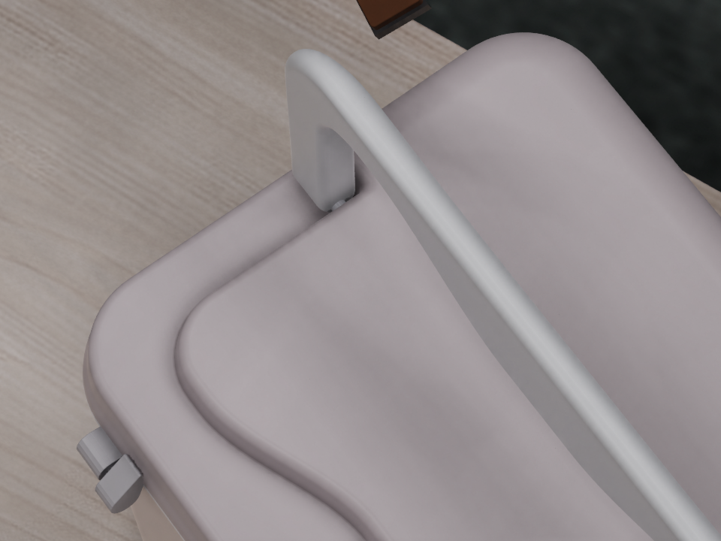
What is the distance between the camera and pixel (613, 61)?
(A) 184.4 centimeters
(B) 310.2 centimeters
(A)
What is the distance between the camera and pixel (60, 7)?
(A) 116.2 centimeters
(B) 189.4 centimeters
(A)
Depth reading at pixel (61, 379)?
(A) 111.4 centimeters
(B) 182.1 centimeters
(A)
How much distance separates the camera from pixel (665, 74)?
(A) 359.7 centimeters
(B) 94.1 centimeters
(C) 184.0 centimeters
(C)
